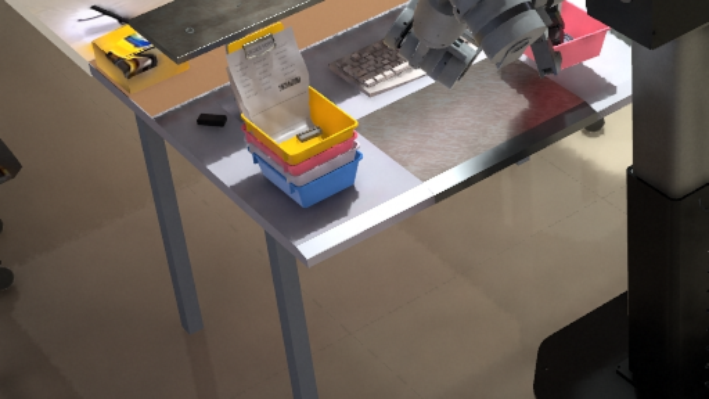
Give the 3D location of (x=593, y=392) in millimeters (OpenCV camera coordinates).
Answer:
(490, 396, 3439)

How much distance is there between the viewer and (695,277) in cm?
321.4

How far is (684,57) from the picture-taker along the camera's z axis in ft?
9.523

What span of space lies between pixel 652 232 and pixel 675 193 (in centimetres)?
12.1

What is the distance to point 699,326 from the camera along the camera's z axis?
3.300 meters

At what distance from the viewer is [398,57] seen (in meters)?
3.533

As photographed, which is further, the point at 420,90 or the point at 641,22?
the point at 420,90

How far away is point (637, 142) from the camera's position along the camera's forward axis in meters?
3.099

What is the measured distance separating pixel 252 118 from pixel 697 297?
36.42 inches

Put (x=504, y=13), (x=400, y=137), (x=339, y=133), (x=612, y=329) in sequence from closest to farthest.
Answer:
1. (x=504, y=13)
2. (x=339, y=133)
3. (x=400, y=137)
4. (x=612, y=329)

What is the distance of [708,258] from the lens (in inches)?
126.32

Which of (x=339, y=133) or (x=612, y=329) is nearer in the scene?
(x=339, y=133)

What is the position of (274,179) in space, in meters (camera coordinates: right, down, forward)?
(-0.153, -0.039, 3.222)

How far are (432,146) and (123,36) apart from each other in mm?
768

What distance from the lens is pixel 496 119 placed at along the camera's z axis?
3.345m

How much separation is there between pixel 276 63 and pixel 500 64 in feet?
2.117

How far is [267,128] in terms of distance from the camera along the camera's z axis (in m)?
3.213

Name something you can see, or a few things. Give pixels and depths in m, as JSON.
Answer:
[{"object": "pink plastic bin", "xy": [324, 157], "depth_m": 3.124}, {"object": "white plastic bin", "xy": [349, 155], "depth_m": 3.163}, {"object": "small black block", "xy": [205, 118], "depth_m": 3.433}, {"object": "blue plastic bin", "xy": [315, 193], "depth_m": 3.160}]
